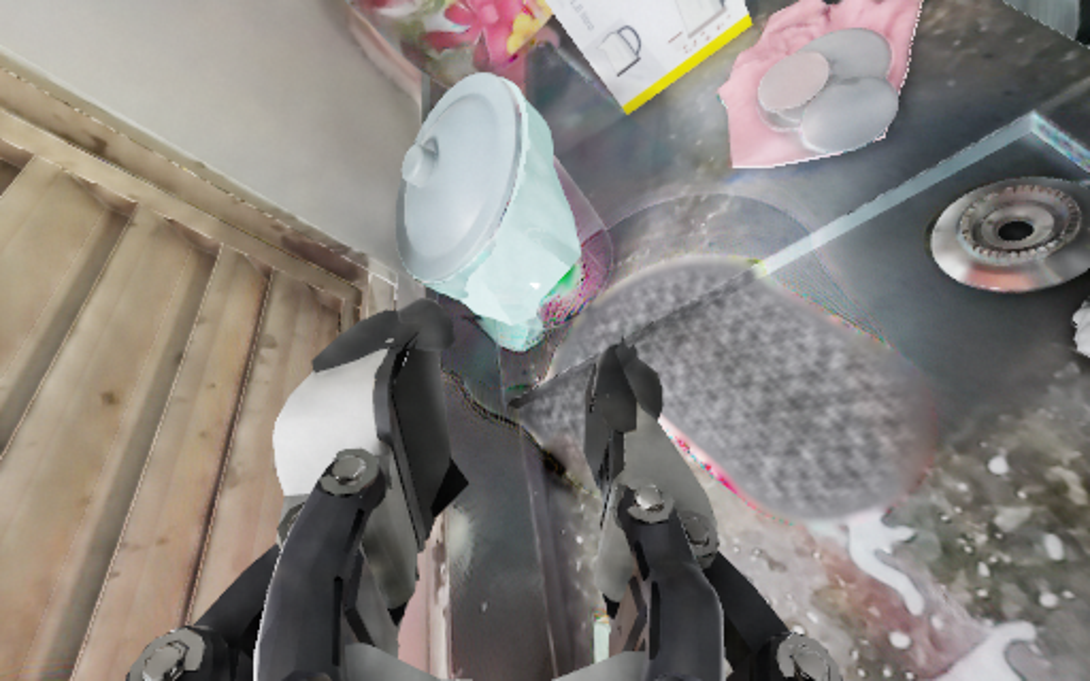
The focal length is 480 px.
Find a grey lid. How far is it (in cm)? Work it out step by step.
Position in the image: (431, 235)
Endpoints: (410, 271), (506, 81)
Size in the image = √((506 - 410)² + (271 - 81)²) = 213 px
True size ≈ 18.2 cm
Depth = focal length × true size / size in the image = 480 × 18.2 / 213 = 41.0 cm
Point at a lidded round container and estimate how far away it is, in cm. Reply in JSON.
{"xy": [512, 279], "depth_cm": 39.5}
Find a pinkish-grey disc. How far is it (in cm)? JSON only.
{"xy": [814, 67], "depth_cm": 41.5}
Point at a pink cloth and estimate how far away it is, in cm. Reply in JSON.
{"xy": [824, 18], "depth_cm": 42.9}
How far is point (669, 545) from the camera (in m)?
0.07
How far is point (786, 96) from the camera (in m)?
0.42
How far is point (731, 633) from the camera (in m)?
0.08
